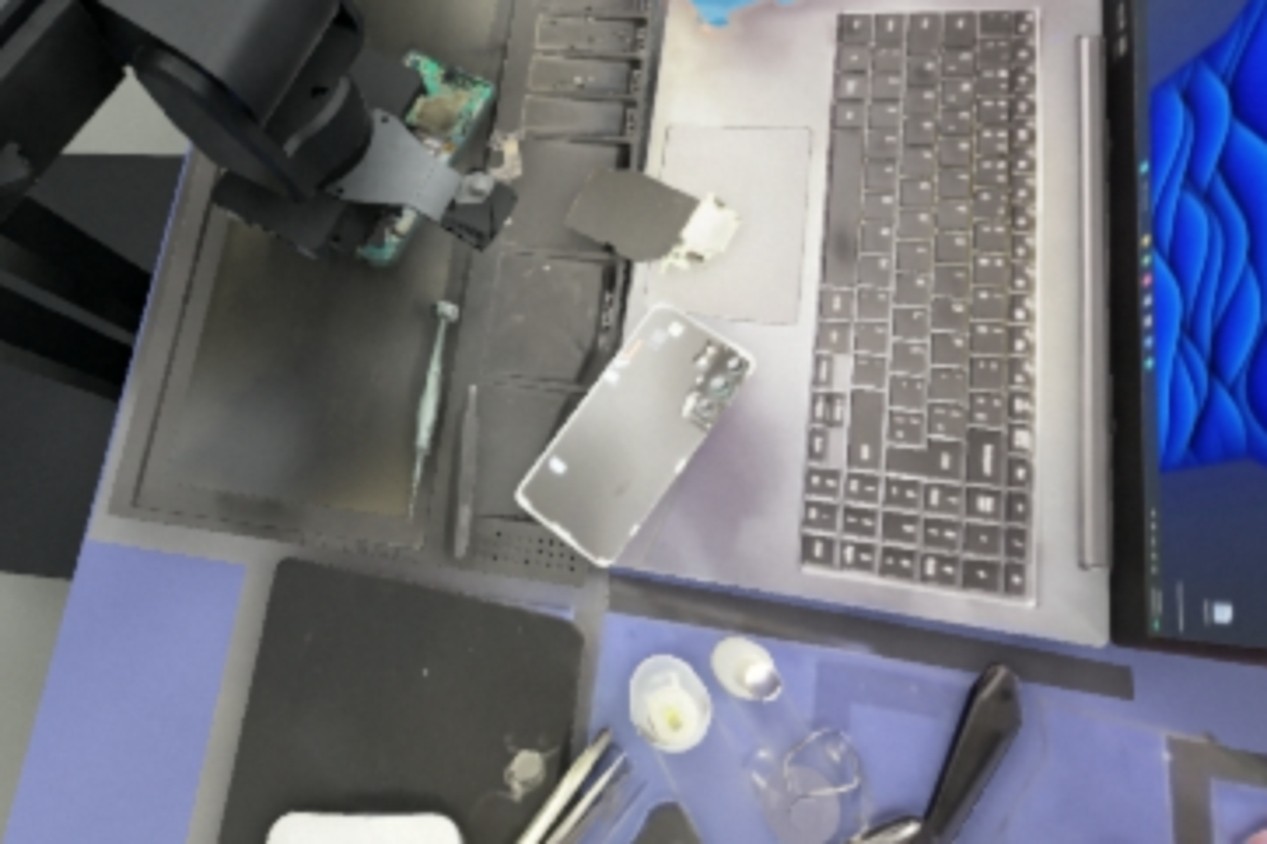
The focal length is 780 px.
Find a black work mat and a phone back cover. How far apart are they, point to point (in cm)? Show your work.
Black work mat: at (222, 436), depth: about 47.9 cm
Phone back cover: at (670, 365), depth: about 43.9 cm
Offset across the image: about 26.9 cm
Depth offset = 47.9 - 43.9 = 4.0 cm
Distance = sqrt(offset across the image^2 + depth offset^2) = sqrt(26.9^2 + 4.0^2) = 27.2 cm
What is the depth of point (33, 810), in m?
0.444
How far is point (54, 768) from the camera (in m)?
0.448
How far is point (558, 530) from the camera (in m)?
0.429
